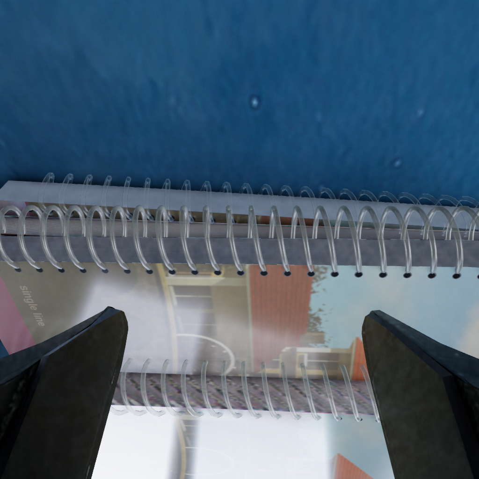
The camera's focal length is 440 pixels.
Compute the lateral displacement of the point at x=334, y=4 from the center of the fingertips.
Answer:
1.4 inches to the right.
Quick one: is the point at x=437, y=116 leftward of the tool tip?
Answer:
nope
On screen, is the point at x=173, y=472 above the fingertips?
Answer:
Nope.
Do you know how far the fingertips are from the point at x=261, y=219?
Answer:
3.2 inches away.
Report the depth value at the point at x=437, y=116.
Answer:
Roughly 8.0 inches from the viewpoint.
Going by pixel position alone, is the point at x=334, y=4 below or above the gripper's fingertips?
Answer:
In the image, the point at x=334, y=4 is above the gripper's fingertips.
